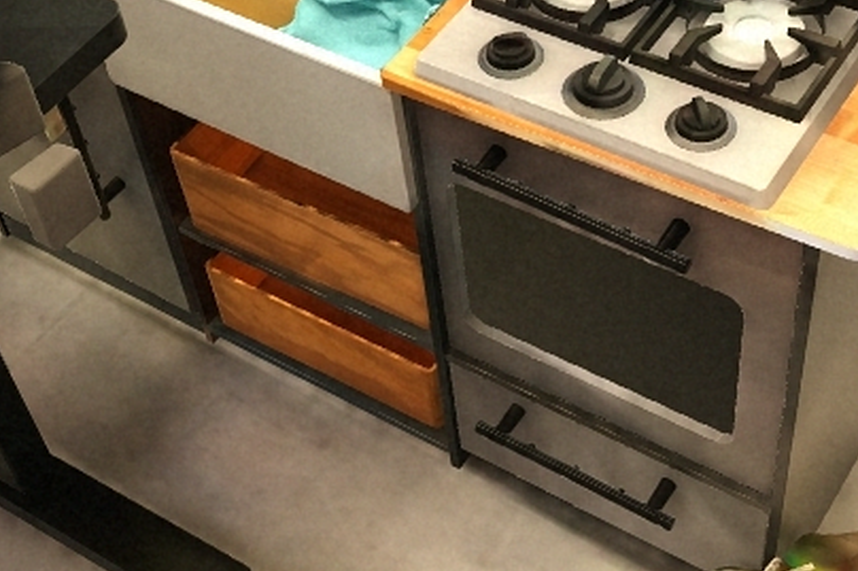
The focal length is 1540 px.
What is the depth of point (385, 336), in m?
1.703
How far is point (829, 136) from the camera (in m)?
1.106
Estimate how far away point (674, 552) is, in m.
1.487
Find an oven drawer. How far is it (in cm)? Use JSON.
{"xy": [627, 474], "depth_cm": 143.6}
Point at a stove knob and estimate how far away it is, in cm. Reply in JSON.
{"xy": [500, 52], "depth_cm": 116.2}
